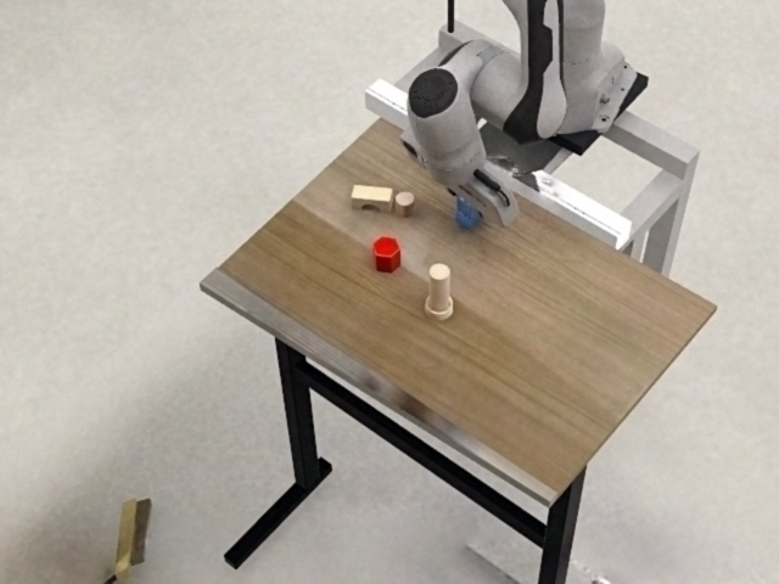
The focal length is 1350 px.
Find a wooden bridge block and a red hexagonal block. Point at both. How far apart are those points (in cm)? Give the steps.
Wooden bridge block: at (360, 198), depth ≈ 207.9 cm
Red hexagonal block: at (382, 252), depth ≈ 199.4 cm
Difference across the image ≈ 9.2 cm
Depth difference = 207.9 - 199.4 = 8.5 cm
Distance = sqrt(difference across the image^2 + depth difference^2) = sqrt(9.2^2 + 8.5^2) = 12.5 cm
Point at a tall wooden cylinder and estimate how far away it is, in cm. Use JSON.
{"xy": [441, 278], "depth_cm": 189.9}
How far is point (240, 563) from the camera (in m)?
2.51
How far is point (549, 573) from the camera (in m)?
2.11
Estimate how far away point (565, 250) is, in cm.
204.2
